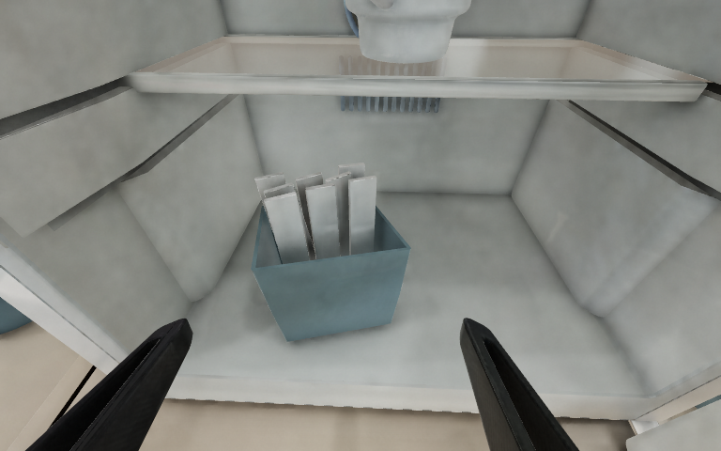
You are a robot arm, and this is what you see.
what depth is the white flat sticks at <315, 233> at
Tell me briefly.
0.184 m or so.

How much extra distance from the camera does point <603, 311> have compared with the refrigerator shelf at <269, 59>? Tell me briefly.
Estimated 0.035 m.

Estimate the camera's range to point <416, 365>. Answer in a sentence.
It's about 0.190 m away.

